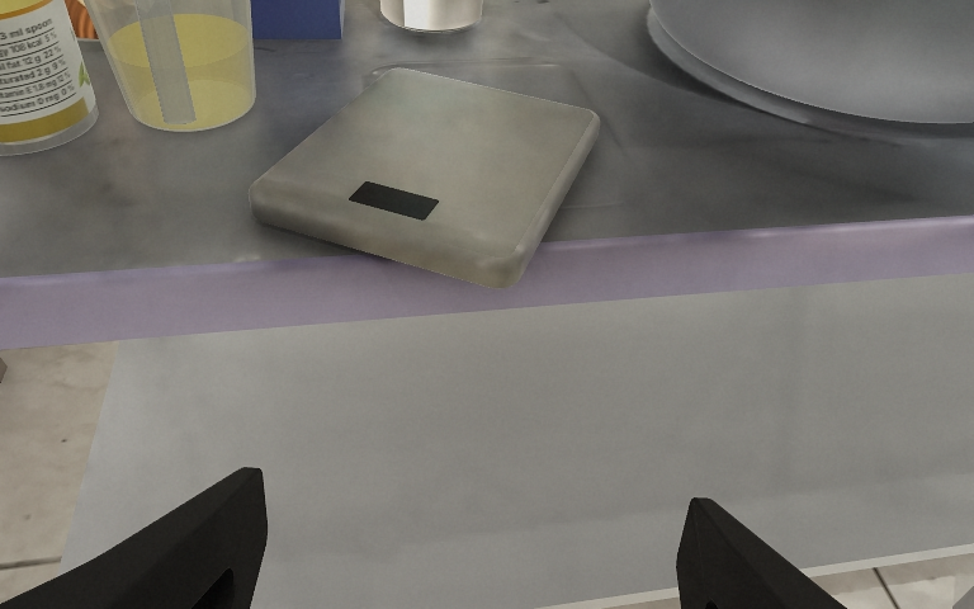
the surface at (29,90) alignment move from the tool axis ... left 24.0 cm; up 0.6 cm
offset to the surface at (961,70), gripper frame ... right 26.1 cm; up 0.8 cm; forward 35.3 cm
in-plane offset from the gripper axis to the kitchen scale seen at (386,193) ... left 5.4 cm; down 3.4 cm
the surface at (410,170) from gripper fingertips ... 28.0 cm
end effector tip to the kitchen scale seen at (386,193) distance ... 26.1 cm
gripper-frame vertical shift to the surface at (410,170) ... down 2.9 cm
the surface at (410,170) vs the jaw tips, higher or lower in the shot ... higher
